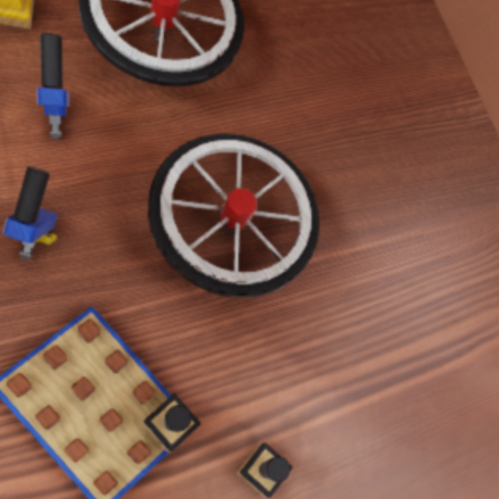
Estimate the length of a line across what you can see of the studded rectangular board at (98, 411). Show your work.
Physical size ≈ 12.7 cm
Edge pixels: (40, 344), (150, 470)
Apparent size = √((150 - 40)² + (470 - 344)²) = 167 px
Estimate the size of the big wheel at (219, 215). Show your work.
Physical size ≈ 14.8 cm
Edge pixels: (148, 215), (319, 215)
Apparent size = 319 - 148 = 171 px
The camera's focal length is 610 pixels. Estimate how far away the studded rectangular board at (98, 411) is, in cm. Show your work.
Distance = focal length · physical size / apparent size = 610 · 12.7 / 167 = 46.4 cm
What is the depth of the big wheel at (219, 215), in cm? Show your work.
Distance = focal length · physical size / apparent size = 610 · 14.8 / 171 = 52.8 cm
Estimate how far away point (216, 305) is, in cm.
52.9
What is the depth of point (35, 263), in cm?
49.6
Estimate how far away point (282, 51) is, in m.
0.62
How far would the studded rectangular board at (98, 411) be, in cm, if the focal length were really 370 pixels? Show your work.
Distance = focal length · physical size / apparent size = 370 · 12.7 / 167 = 28.1 cm
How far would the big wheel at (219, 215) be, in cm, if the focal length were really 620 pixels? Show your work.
Distance = focal length · physical size / apparent size = 620 · 14.8 / 171 = 53.7 cm
